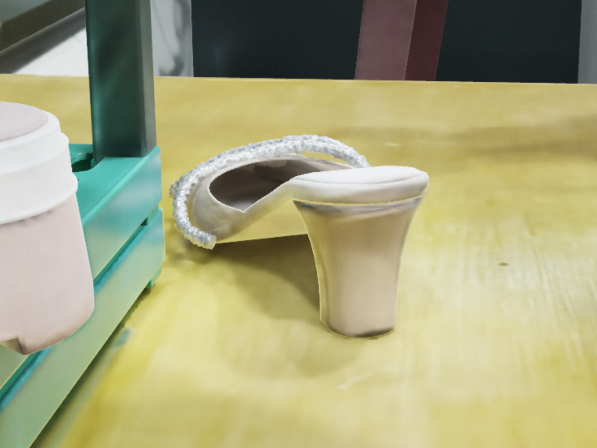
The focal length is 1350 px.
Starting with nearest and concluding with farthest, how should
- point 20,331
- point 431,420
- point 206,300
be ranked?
point 20,331
point 431,420
point 206,300

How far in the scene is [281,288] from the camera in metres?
0.643

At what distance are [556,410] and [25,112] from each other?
0.233 meters

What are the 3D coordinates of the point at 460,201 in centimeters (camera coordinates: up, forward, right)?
(1.3, 77.6, 9.3)

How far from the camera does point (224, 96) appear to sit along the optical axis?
1054mm

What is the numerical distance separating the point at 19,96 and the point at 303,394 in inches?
23.56

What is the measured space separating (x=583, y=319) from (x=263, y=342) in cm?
14.4

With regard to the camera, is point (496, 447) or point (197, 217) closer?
point (496, 447)

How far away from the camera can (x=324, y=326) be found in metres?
0.596

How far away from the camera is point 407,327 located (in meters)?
0.594

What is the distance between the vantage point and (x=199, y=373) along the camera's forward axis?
21.65 inches

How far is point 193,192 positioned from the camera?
70.1cm

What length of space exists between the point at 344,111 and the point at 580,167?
216 millimetres

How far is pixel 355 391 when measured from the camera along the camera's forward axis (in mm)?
532

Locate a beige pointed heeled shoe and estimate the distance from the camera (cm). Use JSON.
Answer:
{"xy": [362, 210], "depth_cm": 55.1}

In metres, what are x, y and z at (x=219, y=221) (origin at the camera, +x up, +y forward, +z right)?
(0.001, 0.665, -0.039)

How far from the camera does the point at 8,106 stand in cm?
41.6

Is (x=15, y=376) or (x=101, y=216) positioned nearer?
(x=15, y=376)
